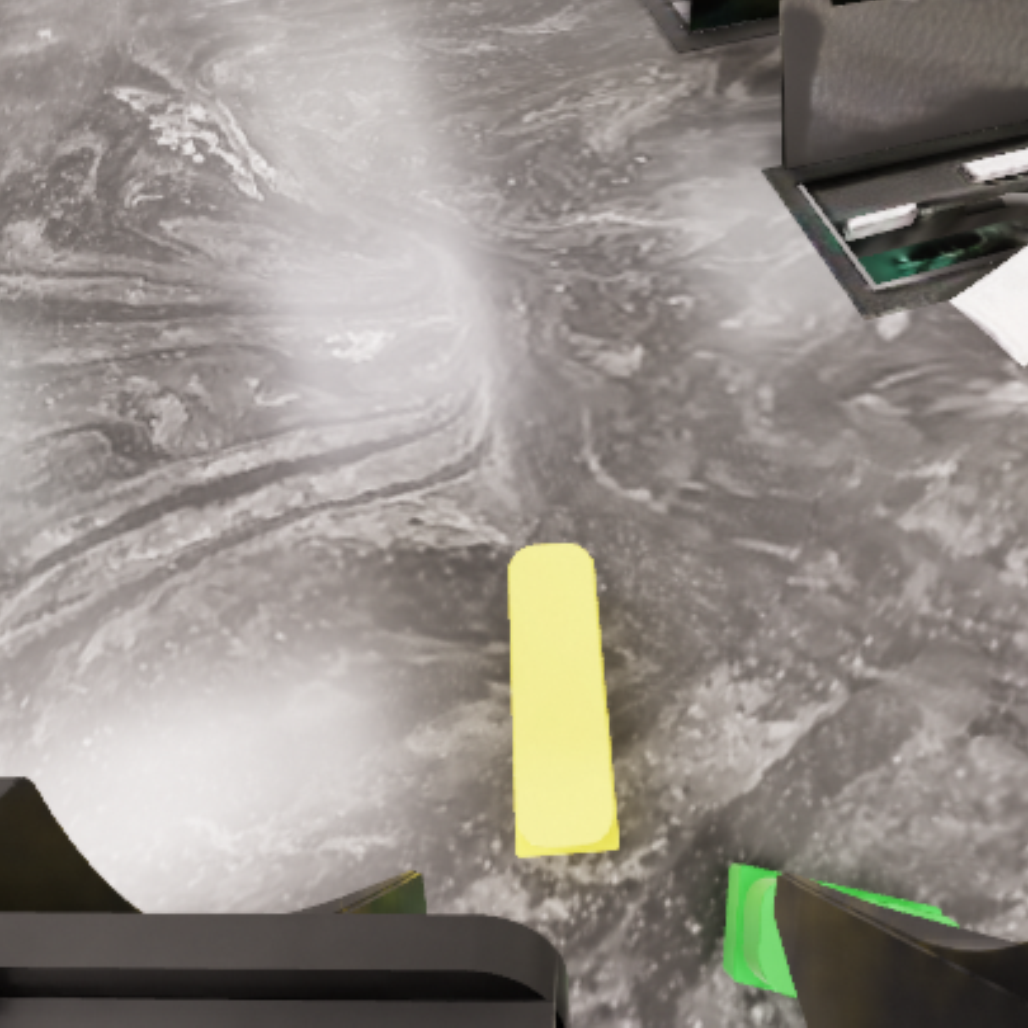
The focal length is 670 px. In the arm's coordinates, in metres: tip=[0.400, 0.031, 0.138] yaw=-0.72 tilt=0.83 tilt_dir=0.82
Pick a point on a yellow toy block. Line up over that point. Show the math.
Yellow toy block: pixel (546, 630)
Where the gripper would land: (589, 870)
Error right in the picture ≈ -0.013 m
Error up in the picture ≈ 0.070 m
Picture right, in the arm's axes = (cos(yaw), sin(yaw)) = (cos(-0.72), sin(-0.72)) = (0.752, -0.659)
Picture up, in the arm's axes = (-sin(yaw), cos(yaw)) = (0.659, 0.752)
Move = error right × picture right + error up × picture up = -0.013 × (0.752, -0.659) + 0.070 × (0.659, 0.752) = (0.036, 0.061) m
New position = tip + move = (0.400, 0.031) + (0.036, 0.061) = (0.436, 0.092) m
Length of the move = √(0.036² + 0.061²) = 0.071 m
Already lined up (within 0.02 m)? 0.071 ≥ 0.02, so no
